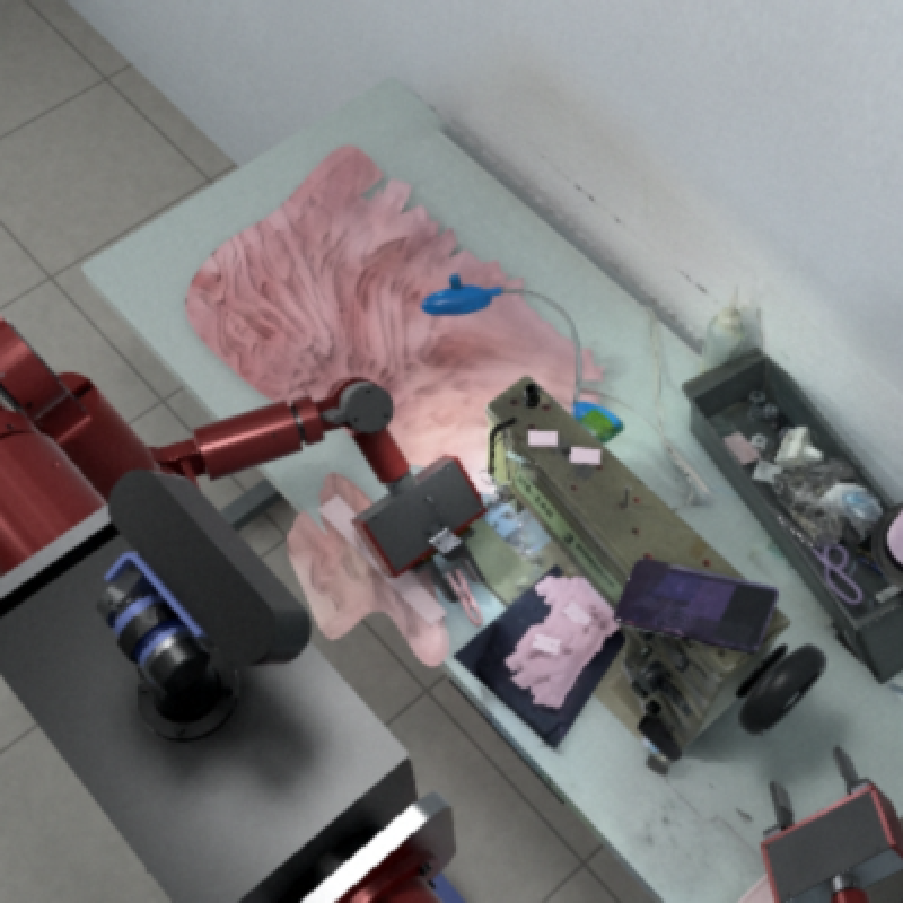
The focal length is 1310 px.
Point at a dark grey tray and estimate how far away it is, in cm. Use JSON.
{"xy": [899, 644], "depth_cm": 165.8}
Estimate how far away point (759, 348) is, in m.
1.818
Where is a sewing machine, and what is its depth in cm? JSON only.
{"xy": [603, 540], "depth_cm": 145.7}
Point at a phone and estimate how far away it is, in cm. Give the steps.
Pixel: (748, 606)
Endpoints: (623, 588), (769, 622)
Size in pixels = sqrt((769 - 623)**2 + (622 - 588)**2) = 150 px
Real size ~ 15.8 cm
Distance from the camera = focal length * real size / size in pixels = 1310 * 15.8 / 150 = 138.0 cm
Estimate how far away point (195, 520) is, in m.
0.823
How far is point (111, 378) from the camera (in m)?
2.736
